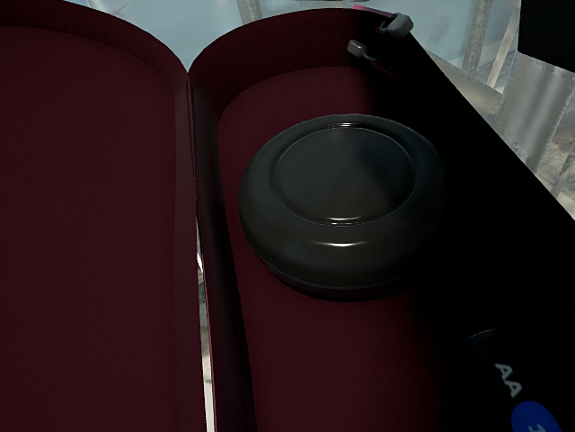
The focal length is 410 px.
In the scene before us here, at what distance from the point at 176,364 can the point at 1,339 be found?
1.58 inches

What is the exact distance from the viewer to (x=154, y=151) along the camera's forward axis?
14.2cm

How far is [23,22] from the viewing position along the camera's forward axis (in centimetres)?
15.6

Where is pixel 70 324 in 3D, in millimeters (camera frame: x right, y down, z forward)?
(-52, 26, 99)

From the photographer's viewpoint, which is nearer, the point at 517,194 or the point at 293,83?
the point at 517,194

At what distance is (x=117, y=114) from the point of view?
15.2 cm

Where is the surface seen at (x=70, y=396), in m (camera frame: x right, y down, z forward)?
(-0.047, 0.039, 0.090)

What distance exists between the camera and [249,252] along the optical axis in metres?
0.129

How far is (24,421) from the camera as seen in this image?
86 millimetres

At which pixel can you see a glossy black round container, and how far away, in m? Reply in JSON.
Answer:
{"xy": [299, 202], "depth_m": 0.109}

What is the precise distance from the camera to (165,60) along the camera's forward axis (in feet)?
0.545

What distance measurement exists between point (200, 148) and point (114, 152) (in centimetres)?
3.0

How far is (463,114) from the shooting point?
125mm

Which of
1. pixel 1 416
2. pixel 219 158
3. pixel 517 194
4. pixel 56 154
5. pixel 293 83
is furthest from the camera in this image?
pixel 293 83

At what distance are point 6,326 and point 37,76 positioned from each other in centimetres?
9.8

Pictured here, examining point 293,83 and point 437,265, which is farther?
point 293,83

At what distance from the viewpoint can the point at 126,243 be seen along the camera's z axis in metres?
0.115

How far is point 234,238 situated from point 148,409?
0.059 meters
